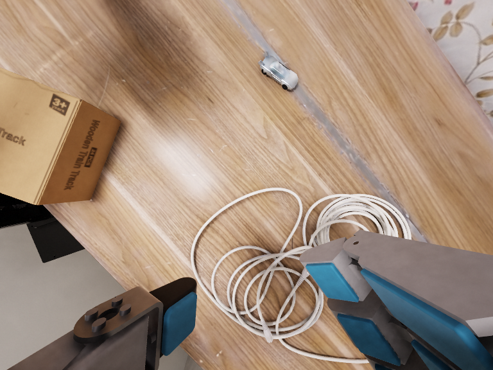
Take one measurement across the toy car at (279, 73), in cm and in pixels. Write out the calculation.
Real size ≈ 6.9 cm
Edge pixels: (263, 60), (295, 86)
Size in the image = sqrt((295 - 263)^2 + (86 - 60)^2) = 41 px
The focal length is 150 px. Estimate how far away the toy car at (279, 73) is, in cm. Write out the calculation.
Distance = focal length * real size / size in the image = 150 * 6.9 / 41 = 25.2 cm
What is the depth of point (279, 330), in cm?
27.5
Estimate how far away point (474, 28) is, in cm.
25.0
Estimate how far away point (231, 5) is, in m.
0.256
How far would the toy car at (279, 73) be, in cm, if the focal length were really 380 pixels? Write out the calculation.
Distance = focal length * real size / size in the image = 380 * 6.9 / 41 = 64.0 cm
